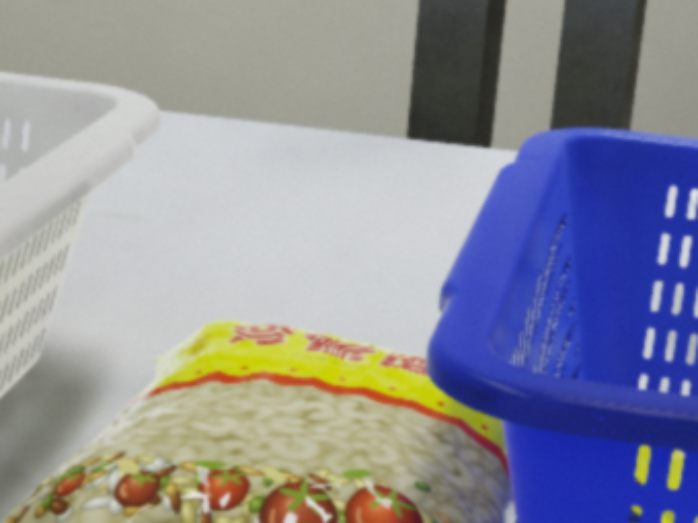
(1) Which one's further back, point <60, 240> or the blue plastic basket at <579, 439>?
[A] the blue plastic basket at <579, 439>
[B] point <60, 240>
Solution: B
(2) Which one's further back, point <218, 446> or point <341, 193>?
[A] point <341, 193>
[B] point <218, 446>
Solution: A
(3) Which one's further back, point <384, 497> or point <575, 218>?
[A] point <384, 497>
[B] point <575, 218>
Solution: B
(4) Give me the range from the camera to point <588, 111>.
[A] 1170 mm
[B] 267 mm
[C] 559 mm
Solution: A
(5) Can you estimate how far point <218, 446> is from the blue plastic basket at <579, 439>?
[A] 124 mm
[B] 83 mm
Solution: A
